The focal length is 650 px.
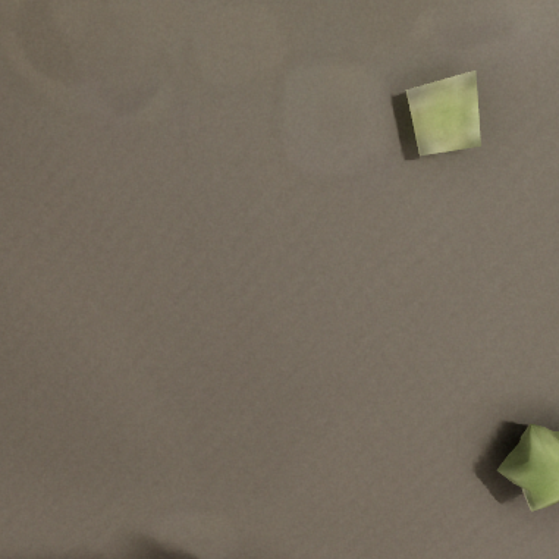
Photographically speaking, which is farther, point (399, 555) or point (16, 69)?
point (399, 555)

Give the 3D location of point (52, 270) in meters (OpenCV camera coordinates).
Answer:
(-0.036, -0.001, 0.103)

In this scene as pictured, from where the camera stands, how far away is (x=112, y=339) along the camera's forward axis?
107 millimetres

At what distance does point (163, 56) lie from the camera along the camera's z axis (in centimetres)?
9.5

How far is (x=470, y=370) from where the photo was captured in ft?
0.366

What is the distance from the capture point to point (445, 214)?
104mm

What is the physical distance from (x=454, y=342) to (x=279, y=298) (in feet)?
0.099

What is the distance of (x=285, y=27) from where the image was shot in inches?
3.71

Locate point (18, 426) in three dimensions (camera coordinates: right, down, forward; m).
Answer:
(-0.045, 0.025, 0.111)

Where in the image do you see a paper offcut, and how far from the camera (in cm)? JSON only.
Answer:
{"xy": [430, 107], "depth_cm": 9.6}

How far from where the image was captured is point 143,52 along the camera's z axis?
94mm

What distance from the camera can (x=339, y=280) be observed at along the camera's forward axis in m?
0.106

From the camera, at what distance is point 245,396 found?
111mm

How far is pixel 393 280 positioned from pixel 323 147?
0.024 metres

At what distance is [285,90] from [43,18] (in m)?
0.036

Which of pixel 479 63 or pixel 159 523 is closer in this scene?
pixel 479 63
